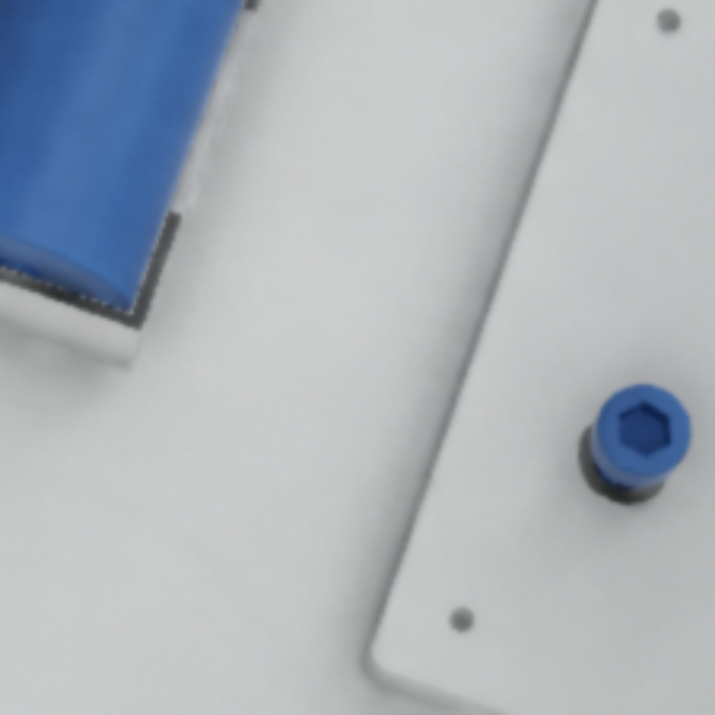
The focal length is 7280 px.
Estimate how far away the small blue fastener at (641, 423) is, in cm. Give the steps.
True size: about 1.4 cm
Opposite edges: (641, 384), (641, 485)
Apparent size = 485 - 384 = 101 px
Distance from the camera = focal length * true size / apparent size = 7280 * 1.4 / 101 = 100.9 cm
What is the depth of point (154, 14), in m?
0.982
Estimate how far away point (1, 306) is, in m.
0.995
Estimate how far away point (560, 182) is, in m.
1.002
